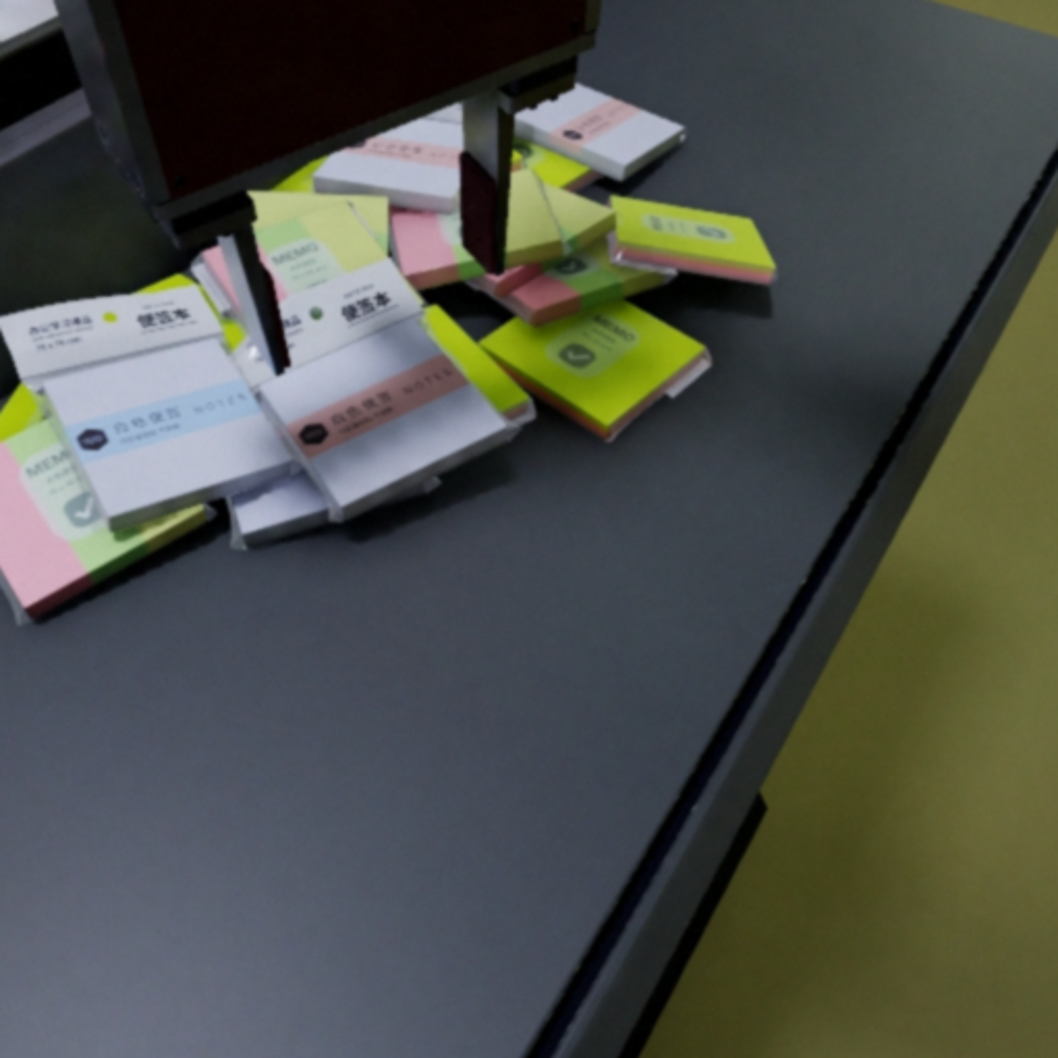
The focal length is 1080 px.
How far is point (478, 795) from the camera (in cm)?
37.3
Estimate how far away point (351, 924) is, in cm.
34.3
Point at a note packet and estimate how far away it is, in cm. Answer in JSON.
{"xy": [378, 366], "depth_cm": 46.5}
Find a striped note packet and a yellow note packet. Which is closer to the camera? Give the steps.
Striped note packet: at (40, 546), depth ≈ 41.8 cm
Yellow note packet: at (727, 241), depth ≈ 54.5 cm
Depths: 41.8 < 54.5
Closer to the camera: striped note packet
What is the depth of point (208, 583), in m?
0.428
